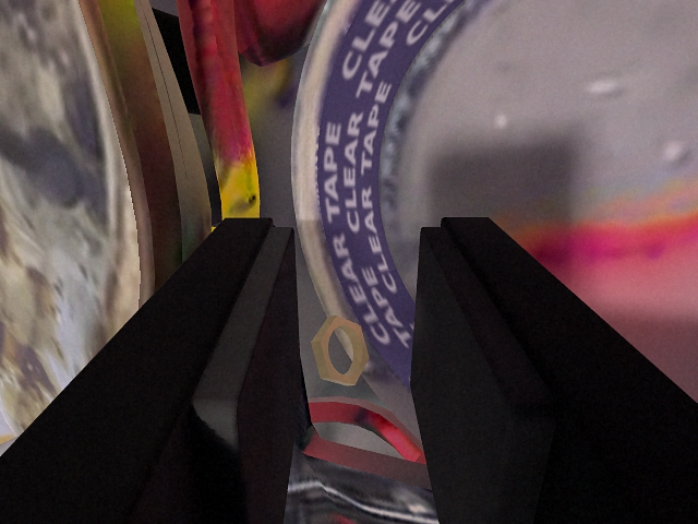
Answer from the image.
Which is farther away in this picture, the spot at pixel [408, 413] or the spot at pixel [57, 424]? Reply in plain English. That's the spot at pixel [408, 413].
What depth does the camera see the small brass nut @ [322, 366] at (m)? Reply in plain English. The small brass nut @ [322, 366] sits about 0.074 metres away.
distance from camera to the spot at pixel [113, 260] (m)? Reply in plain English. Looks like 0.074 metres.
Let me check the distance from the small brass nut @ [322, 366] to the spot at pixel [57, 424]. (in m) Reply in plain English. Just about 0.051 metres.
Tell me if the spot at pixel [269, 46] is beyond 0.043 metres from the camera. yes
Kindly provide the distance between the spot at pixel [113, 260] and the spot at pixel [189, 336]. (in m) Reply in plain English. I get 0.048 metres.
